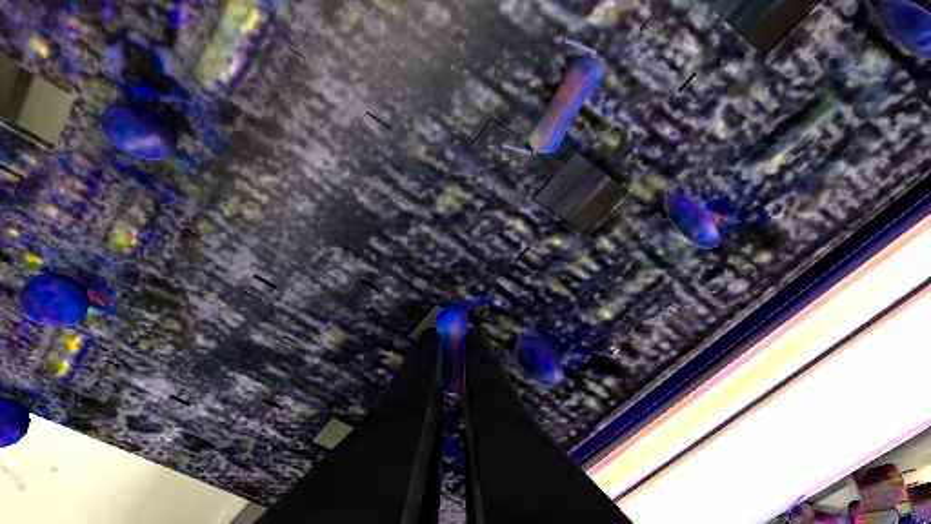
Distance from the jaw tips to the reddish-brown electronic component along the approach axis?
8 mm
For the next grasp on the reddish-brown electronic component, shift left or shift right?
right
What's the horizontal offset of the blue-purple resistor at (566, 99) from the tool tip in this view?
18 mm right
